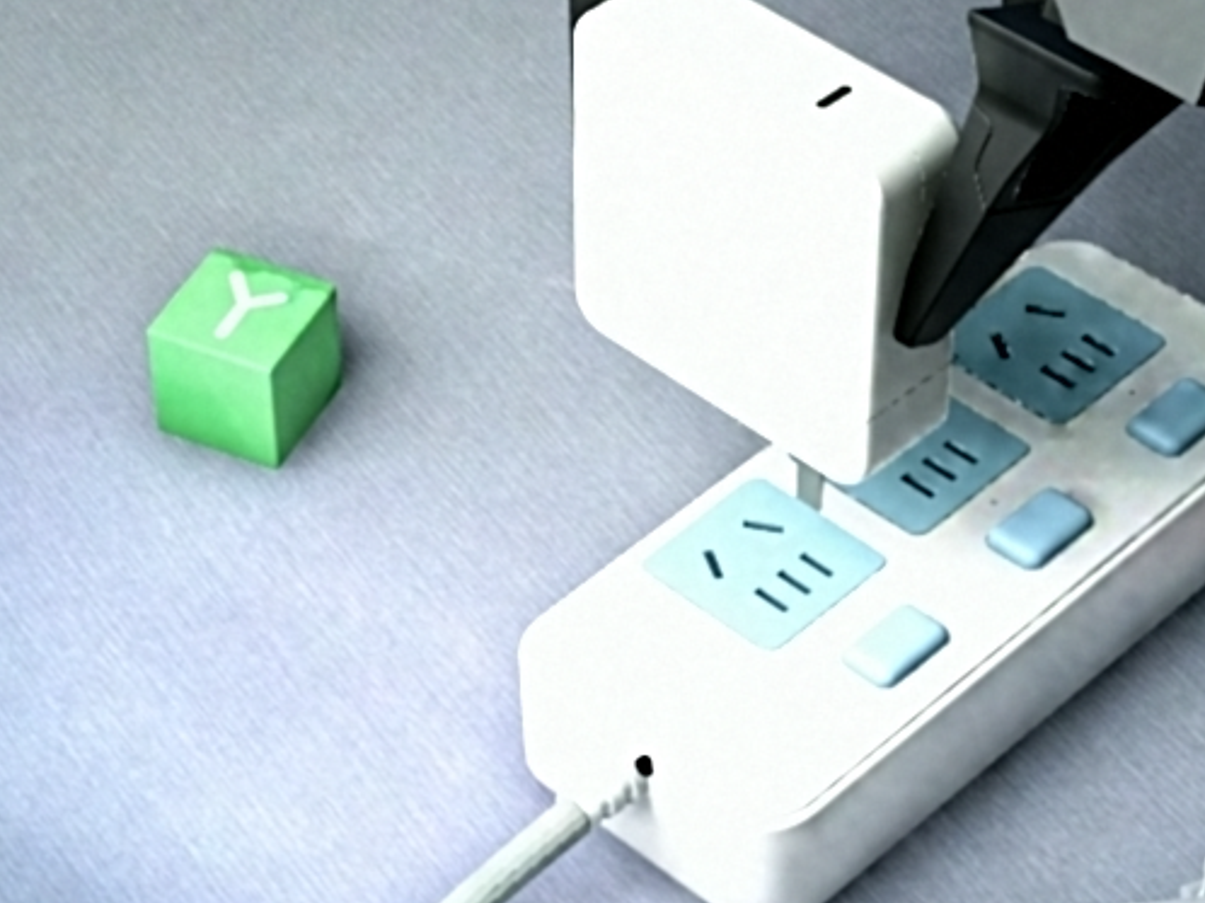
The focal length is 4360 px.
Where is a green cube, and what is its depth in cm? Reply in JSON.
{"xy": [245, 344], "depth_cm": 88.8}
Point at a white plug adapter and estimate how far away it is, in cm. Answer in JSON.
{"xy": [763, 221], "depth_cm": 77.3}
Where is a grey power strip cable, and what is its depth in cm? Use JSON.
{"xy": [540, 850], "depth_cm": 78.9}
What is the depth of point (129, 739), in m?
0.846
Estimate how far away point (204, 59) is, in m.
1.006
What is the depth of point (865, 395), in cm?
77.6
